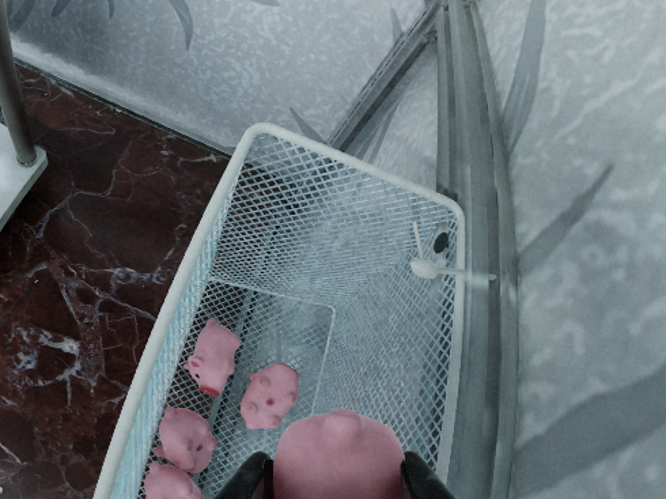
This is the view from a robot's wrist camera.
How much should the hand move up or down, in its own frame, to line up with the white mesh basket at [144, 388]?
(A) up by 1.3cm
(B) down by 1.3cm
A
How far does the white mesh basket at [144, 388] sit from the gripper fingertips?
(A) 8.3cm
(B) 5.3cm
B
